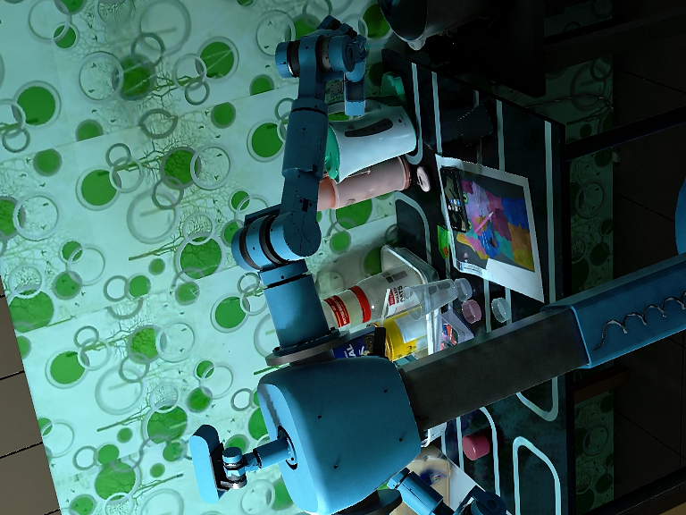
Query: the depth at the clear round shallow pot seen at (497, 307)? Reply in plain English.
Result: The clear round shallow pot seen at (497, 307) lies at roughly 3.06 metres from the camera.
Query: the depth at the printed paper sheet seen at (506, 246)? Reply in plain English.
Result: The printed paper sheet seen at (506, 246) lies at roughly 2.94 metres from the camera.
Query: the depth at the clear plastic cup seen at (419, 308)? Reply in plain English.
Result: The clear plastic cup seen at (419, 308) lies at roughly 3.25 metres from the camera.
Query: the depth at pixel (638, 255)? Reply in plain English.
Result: Pixel (638, 255) lies at roughly 3.77 metres from the camera.
